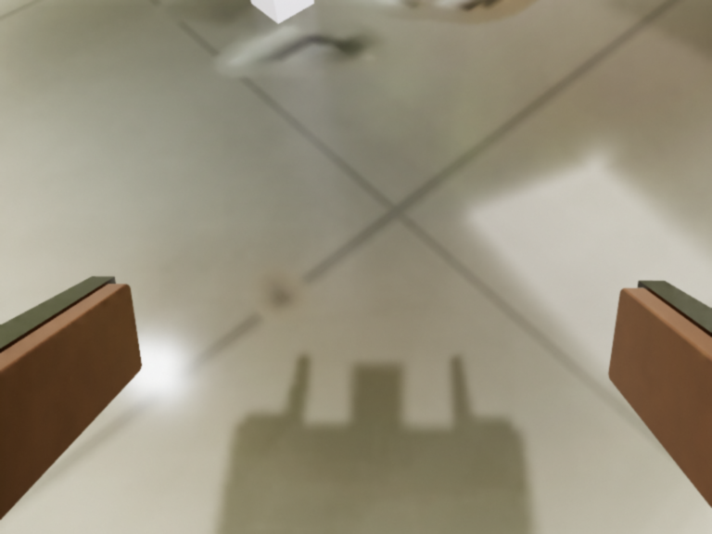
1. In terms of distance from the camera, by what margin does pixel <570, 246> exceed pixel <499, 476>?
Pixel <570, 246> sits 0.064 m further back.
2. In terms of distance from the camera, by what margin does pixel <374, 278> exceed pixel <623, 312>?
Pixel <374, 278> sits 0.251 m further back.
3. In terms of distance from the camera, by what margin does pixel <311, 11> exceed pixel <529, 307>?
Pixel <311, 11> sits 0.148 m further back.
